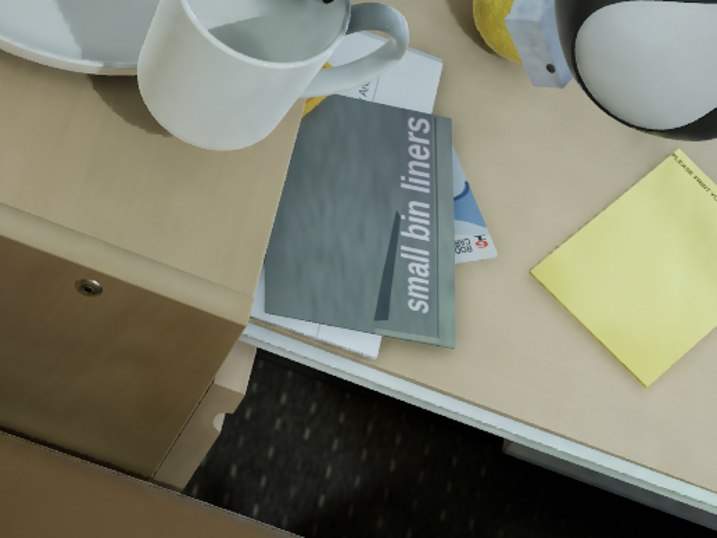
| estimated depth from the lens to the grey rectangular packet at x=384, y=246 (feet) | 5.3 |
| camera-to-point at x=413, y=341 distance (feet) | 5.2 |
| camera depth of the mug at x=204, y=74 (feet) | 4.8 |
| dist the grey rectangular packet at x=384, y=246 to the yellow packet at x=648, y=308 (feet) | 0.5 |
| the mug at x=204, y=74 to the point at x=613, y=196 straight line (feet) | 1.1 |
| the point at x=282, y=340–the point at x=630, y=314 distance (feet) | 0.7 |
